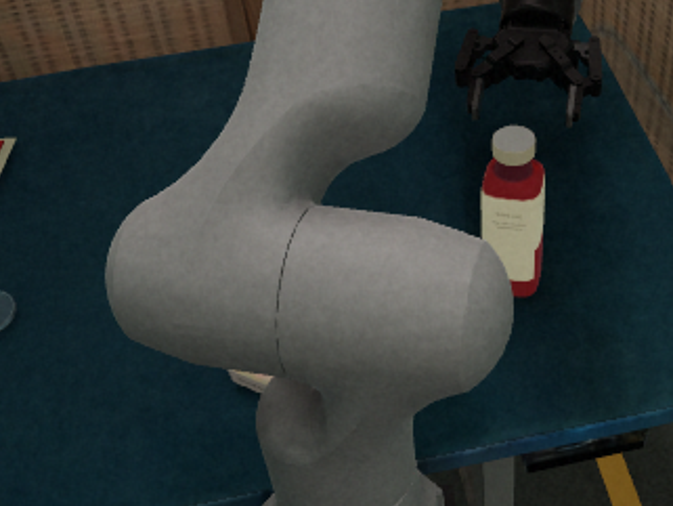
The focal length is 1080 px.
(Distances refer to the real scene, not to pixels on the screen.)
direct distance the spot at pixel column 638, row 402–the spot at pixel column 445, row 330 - 456mm
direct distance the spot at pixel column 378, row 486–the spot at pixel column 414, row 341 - 181mm
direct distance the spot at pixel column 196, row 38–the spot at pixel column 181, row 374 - 794mm
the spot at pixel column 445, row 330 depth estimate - 604mm
